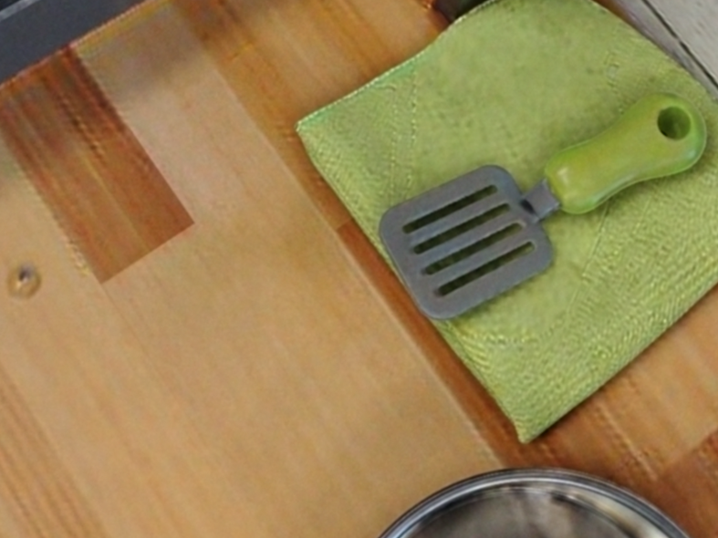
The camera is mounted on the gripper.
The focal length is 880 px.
What distance is the spatula at pixel column 594, row 177 from the camera at? Reply in plain English.
Answer:
It's roughly 224 mm from the lens.
How far away does the spot at column 588, row 430 sit from the point where this was shot? Reply in plain English.
Answer:
Approximately 236 mm.
distance camera the spot at column 217, row 511
Reply in plain English.
Answer:
235 mm or so.
distance from the spatula at pixel column 594, row 177 to the spot at column 217, row 511? Reply in plain English.
Answer:
Approximately 131 mm.
Looking at this photo, what's the depth of the spot at column 696, row 486? Reply in plain English.
Answer:
The depth is 232 mm.
camera to the spot at column 0, row 464 distance pls
Reply in plain English.
Answer:
Somewhere near 239 mm.
